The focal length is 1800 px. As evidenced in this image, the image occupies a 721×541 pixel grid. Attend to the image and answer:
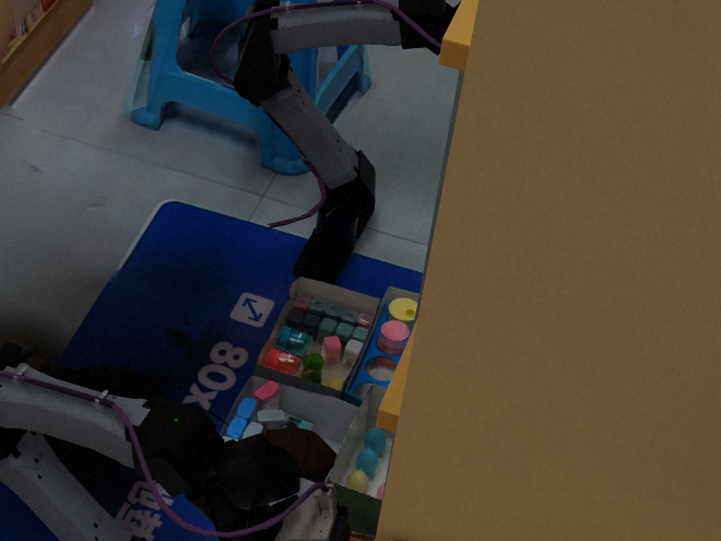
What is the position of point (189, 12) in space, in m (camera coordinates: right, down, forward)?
(-0.293, -0.441, 3.080)

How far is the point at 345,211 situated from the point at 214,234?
8.73 inches

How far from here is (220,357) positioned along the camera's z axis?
2584mm

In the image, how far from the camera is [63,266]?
2.69 meters

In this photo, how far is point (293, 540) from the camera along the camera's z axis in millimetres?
1946

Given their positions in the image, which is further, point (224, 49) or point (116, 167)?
point (224, 49)

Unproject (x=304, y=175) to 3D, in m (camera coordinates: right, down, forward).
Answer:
(-0.091, -0.154, 2.906)

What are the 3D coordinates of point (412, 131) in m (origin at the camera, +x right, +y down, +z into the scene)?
(0.087, -0.234, 3.022)

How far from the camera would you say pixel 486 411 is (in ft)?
3.67

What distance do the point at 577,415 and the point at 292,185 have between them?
1.82 metres

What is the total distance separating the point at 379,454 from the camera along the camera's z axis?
2.47 meters

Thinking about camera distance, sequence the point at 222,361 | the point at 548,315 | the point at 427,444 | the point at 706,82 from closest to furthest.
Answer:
1. the point at 706,82
2. the point at 548,315
3. the point at 427,444
4. the point at 222,361

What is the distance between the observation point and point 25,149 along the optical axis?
9.438ft

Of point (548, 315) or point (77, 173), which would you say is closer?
point (548, 315)

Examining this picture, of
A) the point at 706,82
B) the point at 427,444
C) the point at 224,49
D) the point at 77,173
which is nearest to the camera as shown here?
the point at 706,82

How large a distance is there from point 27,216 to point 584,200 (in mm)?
1881

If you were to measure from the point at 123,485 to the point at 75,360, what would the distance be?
9.49 inches

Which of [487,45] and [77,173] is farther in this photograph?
[77,173]

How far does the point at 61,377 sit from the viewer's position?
252.3cm

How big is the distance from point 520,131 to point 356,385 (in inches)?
61.95

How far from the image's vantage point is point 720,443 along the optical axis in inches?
42.06

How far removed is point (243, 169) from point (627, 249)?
1934mm

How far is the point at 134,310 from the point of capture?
103.75 inches
